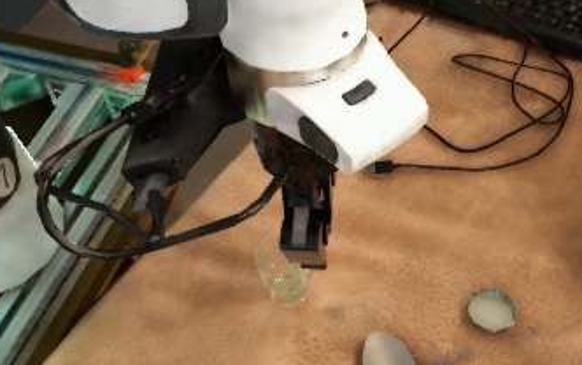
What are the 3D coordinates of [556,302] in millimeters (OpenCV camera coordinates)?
(237, 107, 694)

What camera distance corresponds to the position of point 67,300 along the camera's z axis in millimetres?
788

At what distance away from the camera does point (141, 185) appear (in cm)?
48.0

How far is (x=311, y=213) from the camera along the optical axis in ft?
1.880

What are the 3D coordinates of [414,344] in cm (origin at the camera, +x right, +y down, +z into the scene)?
(10.7, 14.0, 67.7)

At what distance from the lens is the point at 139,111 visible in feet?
1.521

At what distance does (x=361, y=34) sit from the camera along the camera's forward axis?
1.507 ft

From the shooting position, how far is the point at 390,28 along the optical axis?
3.097ft

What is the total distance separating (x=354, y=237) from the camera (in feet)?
2.474

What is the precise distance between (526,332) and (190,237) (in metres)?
0.360

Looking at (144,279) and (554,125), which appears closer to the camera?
(144,279)

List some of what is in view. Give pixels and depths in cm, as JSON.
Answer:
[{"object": "metal jar lid", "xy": [486, 302], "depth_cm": 69.7}, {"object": "usb cable", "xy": [386, 167], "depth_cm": 79.8}, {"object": "metal spoon", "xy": [391, 355], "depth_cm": 66.4}, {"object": "small clear cup", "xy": [291, 290], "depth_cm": 67.5}]

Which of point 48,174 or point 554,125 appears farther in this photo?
point 554,125

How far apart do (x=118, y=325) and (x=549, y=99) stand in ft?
1.646

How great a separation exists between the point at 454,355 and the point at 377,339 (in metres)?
0.068

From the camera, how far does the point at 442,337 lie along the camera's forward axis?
2.230ft

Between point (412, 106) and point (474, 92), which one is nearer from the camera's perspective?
point (412, 106)

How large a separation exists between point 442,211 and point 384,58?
326 millimetres
